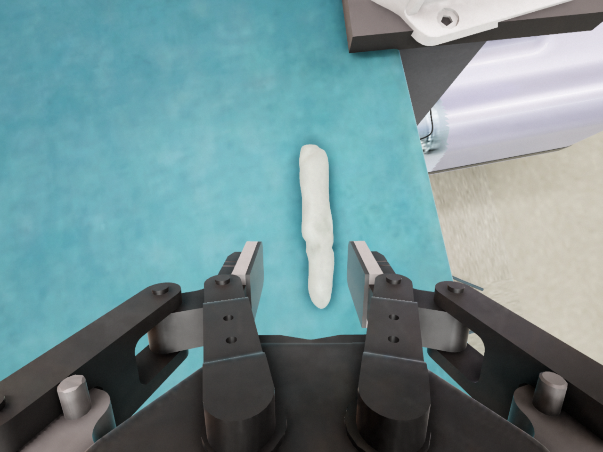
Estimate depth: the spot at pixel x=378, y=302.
Roughly 9.1 centimeters.
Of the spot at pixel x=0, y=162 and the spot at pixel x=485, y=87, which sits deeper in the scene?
I'd go with the spot at pixel x=485, y=87.
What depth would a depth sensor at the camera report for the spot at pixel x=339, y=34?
It's about 28.1 centimeters away.
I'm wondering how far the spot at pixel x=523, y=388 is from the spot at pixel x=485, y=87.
It's about 70.9 centimeters.
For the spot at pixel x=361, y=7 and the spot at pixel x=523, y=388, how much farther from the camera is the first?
Depth difference is 18.3 centimeters.
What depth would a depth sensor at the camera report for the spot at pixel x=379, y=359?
Approximately 6.6 centimeters.
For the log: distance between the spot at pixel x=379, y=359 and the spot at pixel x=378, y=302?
Somewhere around 2.6 centimeters.
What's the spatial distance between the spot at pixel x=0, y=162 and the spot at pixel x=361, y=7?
Somewhere around 30.4 centimeters.
